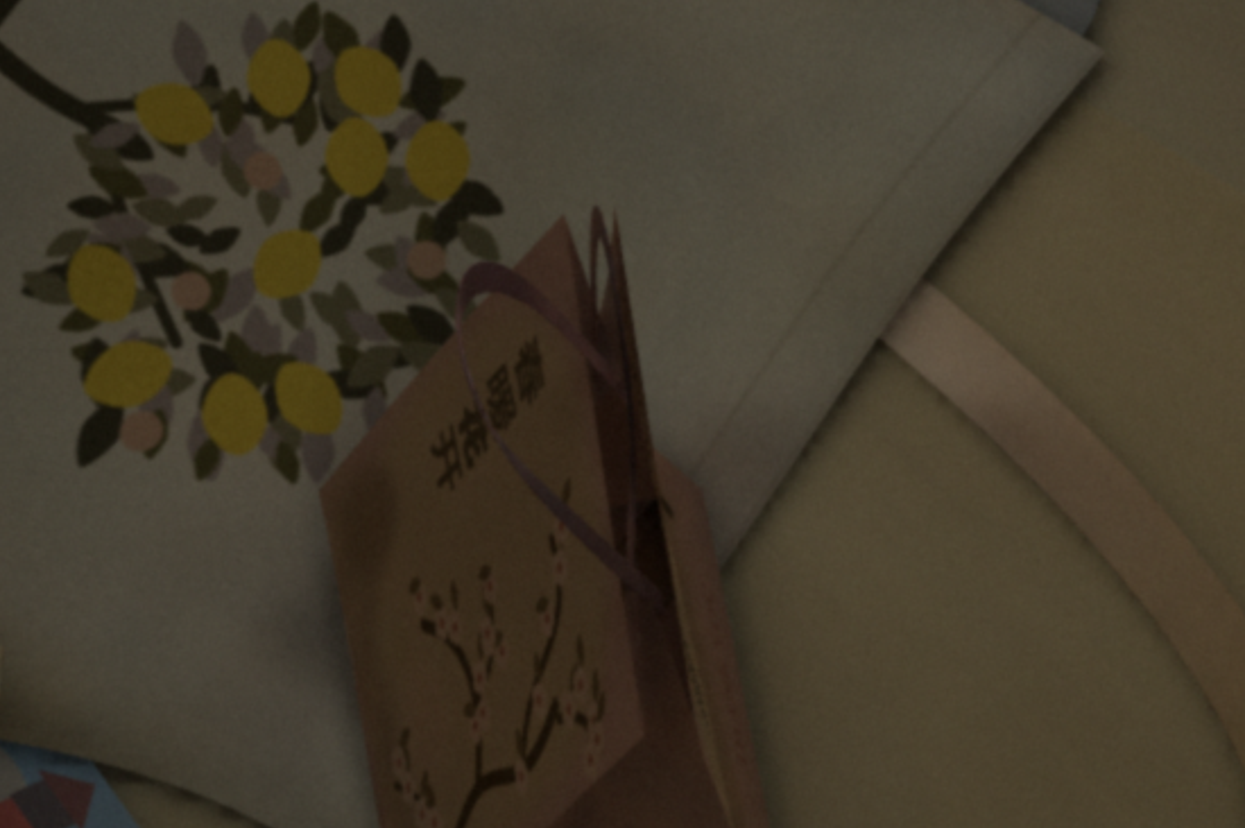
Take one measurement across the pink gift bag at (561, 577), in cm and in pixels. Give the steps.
Physical size: about 12.0 cm
Edge pixels: (344, 616), (715, 550)
Size in the image = sqrt((715 - 344)^2 + (616 - 550)^2) = 377 px
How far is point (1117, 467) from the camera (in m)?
1.590
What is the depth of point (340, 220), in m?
1.599
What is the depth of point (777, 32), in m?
1.627
